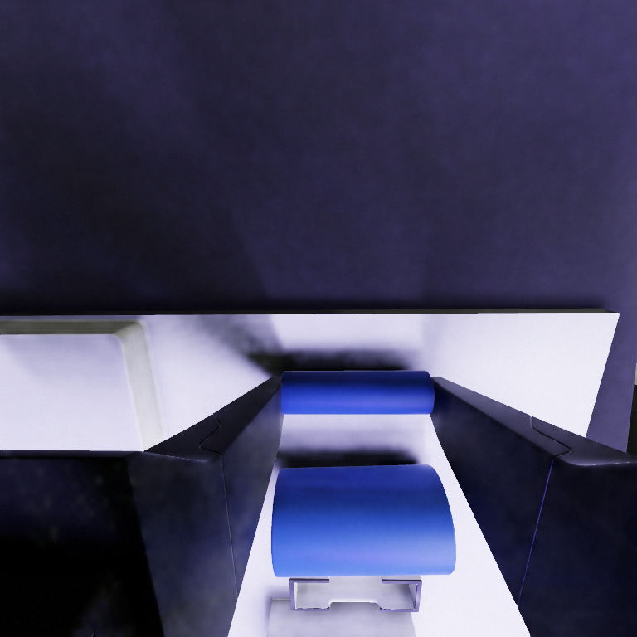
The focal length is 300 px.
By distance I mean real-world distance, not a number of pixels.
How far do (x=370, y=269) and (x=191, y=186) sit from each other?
0.219 feet

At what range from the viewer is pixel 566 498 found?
0.169 ft

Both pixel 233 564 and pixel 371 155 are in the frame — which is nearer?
pixel 233 564

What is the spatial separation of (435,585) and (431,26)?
0.716ft

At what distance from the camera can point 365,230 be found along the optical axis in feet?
0.342

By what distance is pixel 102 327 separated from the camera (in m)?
0.102

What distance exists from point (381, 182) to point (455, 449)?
0.278 ft

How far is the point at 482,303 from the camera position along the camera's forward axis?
111 mm

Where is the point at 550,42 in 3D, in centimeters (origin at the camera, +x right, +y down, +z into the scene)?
(6.8, -8.1, 8.9)

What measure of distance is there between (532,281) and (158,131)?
0.136 m

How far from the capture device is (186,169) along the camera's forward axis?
0.100 meters

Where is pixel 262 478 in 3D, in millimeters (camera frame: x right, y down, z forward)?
(-15, 42, 79)

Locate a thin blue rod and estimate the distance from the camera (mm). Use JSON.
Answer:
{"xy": [359, 401], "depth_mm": 97}

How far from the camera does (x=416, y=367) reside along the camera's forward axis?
0.112 metres

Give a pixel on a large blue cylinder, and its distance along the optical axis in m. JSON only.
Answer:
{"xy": [377, 526], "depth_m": 0.096}

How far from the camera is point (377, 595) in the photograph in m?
0.134

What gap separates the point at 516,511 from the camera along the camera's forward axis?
0.063m
